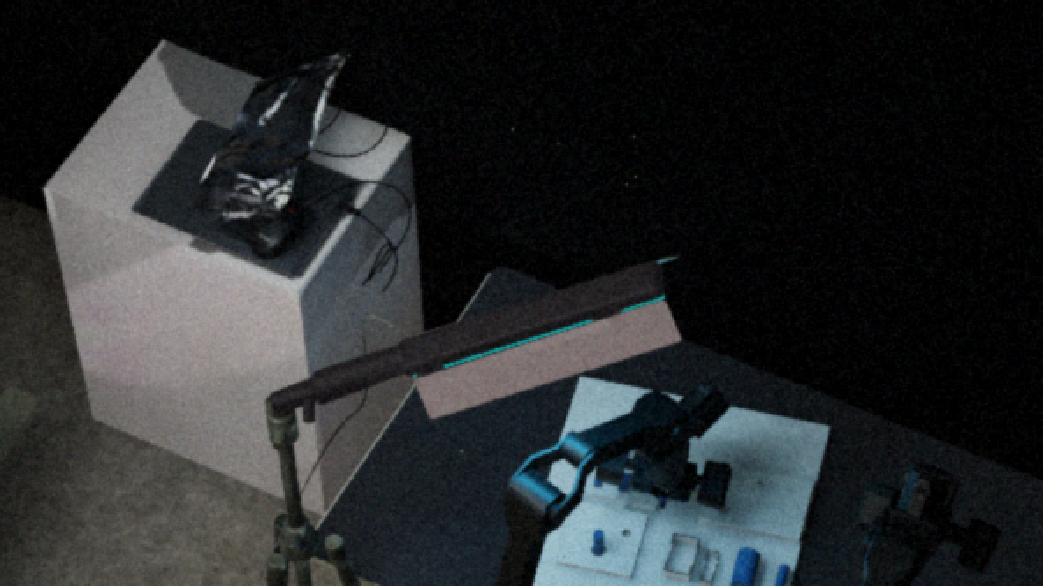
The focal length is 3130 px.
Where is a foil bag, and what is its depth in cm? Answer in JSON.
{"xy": [289, 131], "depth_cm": 514.1}
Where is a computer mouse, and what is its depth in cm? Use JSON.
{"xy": [287, 224], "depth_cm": 509.5}
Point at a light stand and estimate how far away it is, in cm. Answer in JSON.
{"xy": [616, 329], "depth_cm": 390.6}
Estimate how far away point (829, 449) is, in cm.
462.0
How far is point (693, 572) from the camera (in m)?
4.478
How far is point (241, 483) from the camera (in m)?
5.623
